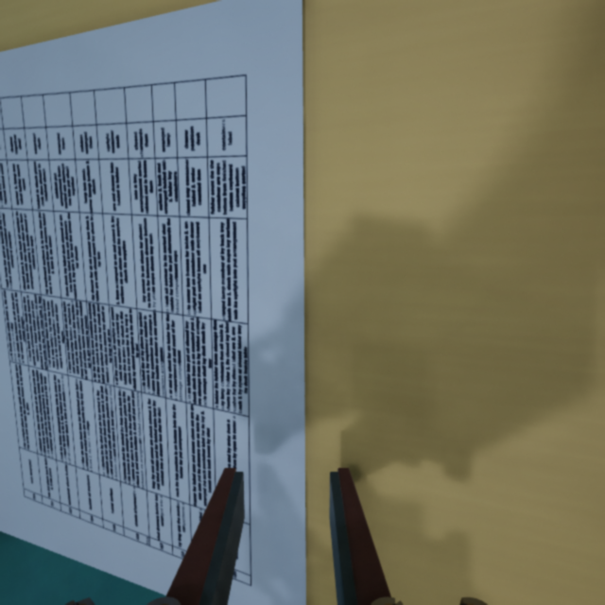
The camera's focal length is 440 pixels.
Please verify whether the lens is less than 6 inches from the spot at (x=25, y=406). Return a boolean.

false

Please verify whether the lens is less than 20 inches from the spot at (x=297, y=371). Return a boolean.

true

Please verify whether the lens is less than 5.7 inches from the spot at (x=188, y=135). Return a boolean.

false

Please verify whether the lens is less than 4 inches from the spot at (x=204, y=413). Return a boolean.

false

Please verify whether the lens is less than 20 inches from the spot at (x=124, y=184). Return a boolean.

true

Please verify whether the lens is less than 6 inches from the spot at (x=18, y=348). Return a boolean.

false

